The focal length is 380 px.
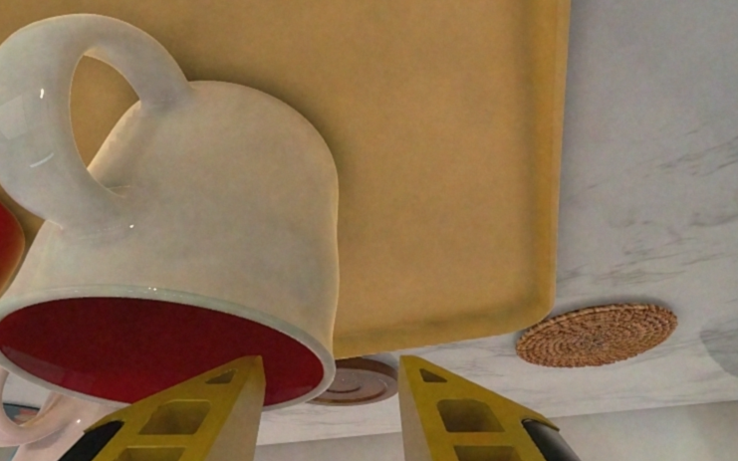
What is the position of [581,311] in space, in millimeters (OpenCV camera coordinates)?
(140, 52, 267)

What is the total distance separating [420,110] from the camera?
135mm

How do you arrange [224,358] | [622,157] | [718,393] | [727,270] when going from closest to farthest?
[224,358]
[622,157]
[727,270]
[718,393]

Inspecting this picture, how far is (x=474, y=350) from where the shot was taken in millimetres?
327

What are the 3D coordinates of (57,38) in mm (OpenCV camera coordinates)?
(-57, -35, 65)

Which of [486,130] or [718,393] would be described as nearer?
[486,130]

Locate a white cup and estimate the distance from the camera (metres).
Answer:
[185, 199], 0.084 metres

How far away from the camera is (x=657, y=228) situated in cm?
20.4

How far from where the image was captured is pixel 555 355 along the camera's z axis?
327mm

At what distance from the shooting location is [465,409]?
8.8cm

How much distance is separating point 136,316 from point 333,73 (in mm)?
110

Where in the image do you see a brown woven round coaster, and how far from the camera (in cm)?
(584, 341), 30.5 cm

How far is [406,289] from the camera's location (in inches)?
9.22

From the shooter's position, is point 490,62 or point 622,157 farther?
point 622,157

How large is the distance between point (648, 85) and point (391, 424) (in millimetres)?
488

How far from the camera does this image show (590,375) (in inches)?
15.10

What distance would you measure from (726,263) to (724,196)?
0.230 ft

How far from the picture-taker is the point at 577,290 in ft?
0.828

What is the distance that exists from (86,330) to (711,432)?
1.998 ft
